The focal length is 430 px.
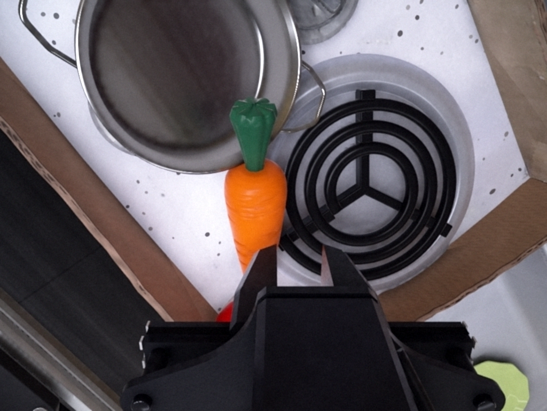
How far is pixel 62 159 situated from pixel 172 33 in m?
0.076

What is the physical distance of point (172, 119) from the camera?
202mm

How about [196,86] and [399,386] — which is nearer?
[399,386]

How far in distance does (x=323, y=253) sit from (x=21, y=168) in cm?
74.5

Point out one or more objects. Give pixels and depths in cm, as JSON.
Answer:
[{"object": "cardboard fence", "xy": [484, 268], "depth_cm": 23.5}, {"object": "carrot", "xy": [255, 124], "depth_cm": 16.9}]

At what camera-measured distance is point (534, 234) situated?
0.232 m

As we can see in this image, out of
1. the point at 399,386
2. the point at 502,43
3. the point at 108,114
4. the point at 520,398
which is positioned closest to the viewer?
the point at 399,386

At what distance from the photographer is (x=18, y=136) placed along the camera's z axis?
174 mm

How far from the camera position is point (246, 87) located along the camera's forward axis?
0.707 feet

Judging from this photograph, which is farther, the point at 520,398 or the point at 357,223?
the point at 520,398

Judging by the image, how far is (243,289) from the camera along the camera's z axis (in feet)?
0.460

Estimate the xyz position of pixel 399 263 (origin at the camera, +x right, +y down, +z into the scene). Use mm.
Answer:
(72, 33, 246)

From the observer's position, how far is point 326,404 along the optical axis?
0.073m

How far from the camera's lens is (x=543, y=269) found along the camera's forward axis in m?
0.290

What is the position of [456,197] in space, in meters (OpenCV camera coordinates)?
(0.104, -0.004, 0.248)

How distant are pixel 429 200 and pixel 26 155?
0.195 metres

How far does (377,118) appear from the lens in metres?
0.231
